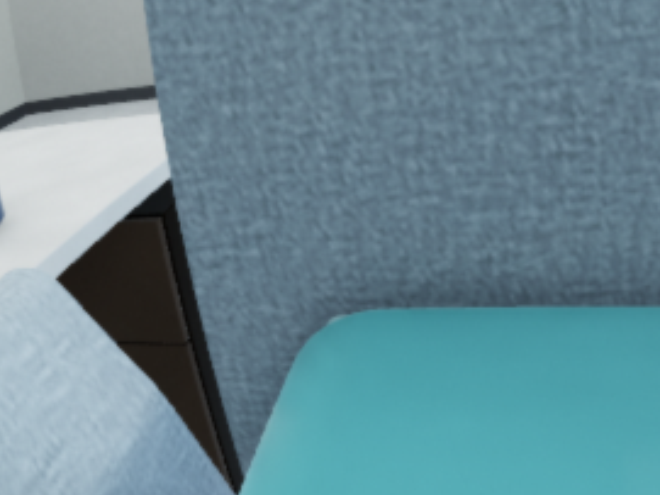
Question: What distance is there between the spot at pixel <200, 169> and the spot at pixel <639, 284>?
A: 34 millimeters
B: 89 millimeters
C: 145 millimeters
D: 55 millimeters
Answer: C

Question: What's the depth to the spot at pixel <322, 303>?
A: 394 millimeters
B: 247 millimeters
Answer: B

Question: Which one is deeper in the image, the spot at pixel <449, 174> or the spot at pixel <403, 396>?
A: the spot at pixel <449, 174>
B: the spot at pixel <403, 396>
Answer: A

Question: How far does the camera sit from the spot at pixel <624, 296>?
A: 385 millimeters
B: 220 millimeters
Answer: B

